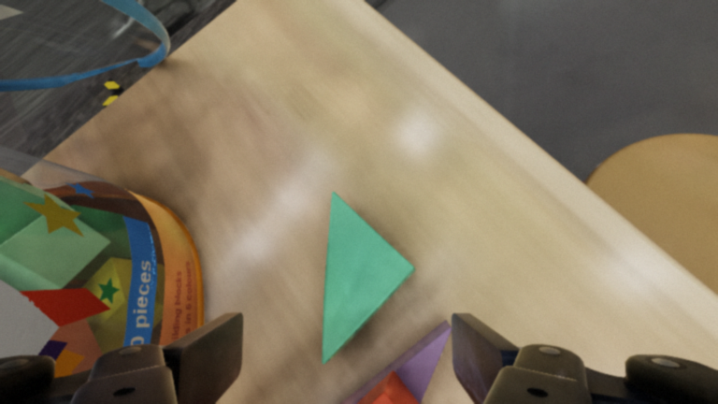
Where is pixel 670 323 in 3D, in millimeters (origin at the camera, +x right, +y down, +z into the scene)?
(180, 70, 174)

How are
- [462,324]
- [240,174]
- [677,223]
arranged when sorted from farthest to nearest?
[677,223]
[240,174]
[462,324]

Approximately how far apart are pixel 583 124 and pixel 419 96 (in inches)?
49.41

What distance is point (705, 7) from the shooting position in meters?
1.198

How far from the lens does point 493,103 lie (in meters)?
1.262

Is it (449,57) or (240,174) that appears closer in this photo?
(240,174)

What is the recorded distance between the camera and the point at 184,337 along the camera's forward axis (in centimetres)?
8.0

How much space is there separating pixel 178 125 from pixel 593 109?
4.701ft

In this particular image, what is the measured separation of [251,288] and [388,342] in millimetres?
109

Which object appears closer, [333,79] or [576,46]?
[333,79]

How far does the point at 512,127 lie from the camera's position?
222 mm

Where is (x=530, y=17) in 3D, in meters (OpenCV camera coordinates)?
(0.761, -0.819, 1.336)

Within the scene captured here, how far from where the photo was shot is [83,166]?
0.299m

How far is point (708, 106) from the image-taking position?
1101 mm

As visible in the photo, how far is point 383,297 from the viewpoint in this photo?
17.6 centimetres

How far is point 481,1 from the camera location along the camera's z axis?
1406mm

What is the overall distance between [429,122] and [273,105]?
139 mm
